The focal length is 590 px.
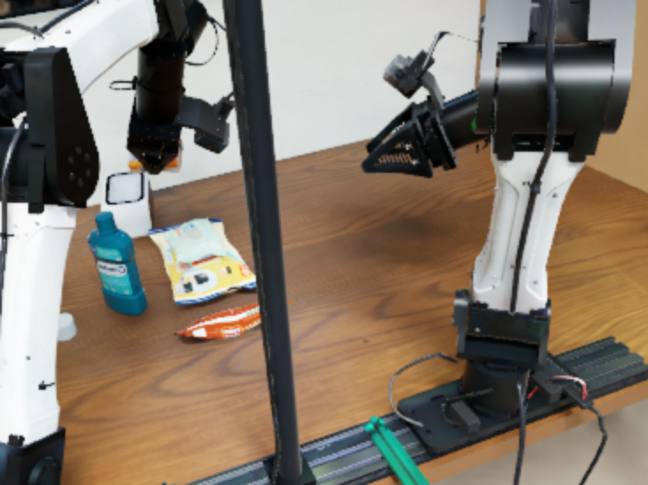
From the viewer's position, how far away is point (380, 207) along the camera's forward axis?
111.7 centimetres

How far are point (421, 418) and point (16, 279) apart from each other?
1.438 feet

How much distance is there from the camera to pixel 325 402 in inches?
28.19

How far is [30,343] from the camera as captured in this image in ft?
1.471

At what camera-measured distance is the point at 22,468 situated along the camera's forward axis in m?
0.434

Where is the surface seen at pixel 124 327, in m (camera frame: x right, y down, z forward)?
(-0.300, 0.127, 0.834)

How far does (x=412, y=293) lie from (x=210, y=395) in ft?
1.110

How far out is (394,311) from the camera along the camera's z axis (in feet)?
2.827

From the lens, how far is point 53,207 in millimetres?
451

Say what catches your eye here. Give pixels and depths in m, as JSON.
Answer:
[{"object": "teal mouthwash bottle", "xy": [129, 291], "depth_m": 0.827}, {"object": "red snack bar packet", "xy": [216, 328], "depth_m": 0.801}]

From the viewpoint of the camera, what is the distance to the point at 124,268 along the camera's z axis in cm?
80.5

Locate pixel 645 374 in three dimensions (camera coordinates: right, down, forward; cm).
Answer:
(36.0, 15.4, 75.2)

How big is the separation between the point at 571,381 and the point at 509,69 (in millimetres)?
395

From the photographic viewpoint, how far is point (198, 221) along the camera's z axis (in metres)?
0.991

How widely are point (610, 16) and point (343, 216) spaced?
2.285 ft
